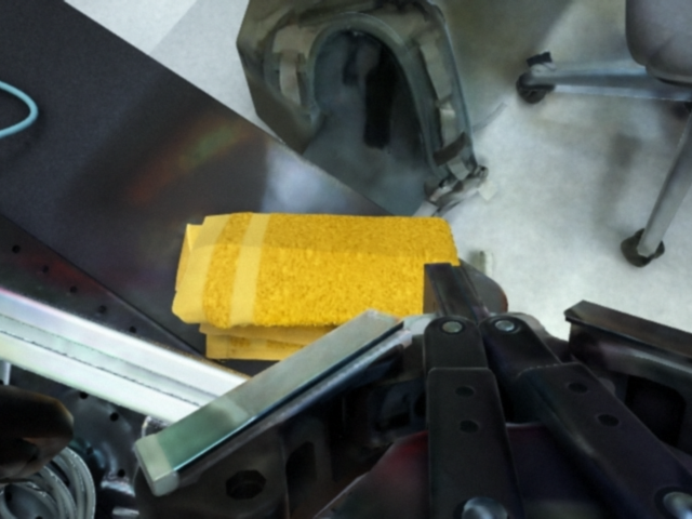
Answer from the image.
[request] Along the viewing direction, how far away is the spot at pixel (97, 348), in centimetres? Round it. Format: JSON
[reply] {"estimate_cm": 35}
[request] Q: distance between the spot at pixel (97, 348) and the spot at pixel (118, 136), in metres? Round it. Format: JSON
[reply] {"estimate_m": 0.17}
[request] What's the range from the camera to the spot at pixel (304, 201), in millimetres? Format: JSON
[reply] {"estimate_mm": 428}
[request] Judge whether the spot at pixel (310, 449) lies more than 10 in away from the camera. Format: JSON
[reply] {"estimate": false}
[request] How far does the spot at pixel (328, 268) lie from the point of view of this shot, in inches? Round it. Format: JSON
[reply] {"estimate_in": 14}
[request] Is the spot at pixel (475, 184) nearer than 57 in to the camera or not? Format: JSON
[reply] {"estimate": true}
